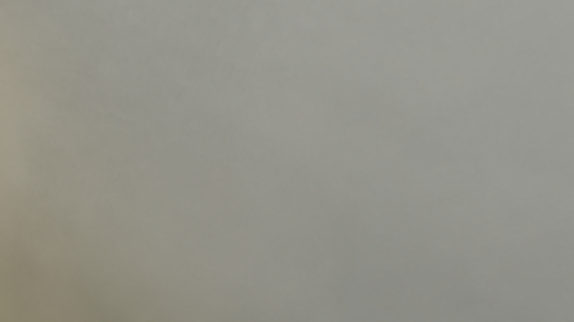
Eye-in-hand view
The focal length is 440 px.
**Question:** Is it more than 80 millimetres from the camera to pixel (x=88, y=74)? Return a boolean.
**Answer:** True

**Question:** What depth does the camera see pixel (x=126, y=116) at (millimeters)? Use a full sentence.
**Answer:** Seen from the camera, pixel (x=126, y=116) lies at a depth of 131 millimetres.

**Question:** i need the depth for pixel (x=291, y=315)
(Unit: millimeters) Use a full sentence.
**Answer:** The distance between the camera and pixel (x=291, y=315) comes out to 103 millimetres.

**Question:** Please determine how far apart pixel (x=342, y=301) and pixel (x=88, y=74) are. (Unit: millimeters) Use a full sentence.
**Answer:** In the real scene, pixel (x=342, y=301) and pixel (x=88, y=74) are separated by 106 millimetres, point to point.

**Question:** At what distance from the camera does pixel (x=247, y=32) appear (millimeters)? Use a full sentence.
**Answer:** Pixel (x=247, y=32) sits 111 millimetres from the camera.

